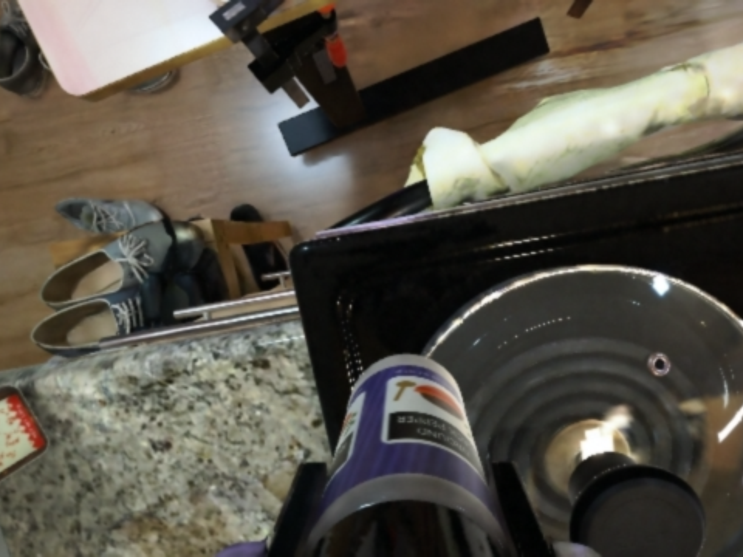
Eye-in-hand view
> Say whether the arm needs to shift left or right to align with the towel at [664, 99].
Right
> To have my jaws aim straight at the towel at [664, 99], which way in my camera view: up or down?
Up
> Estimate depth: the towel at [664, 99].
Approximately 27.2 centimeters
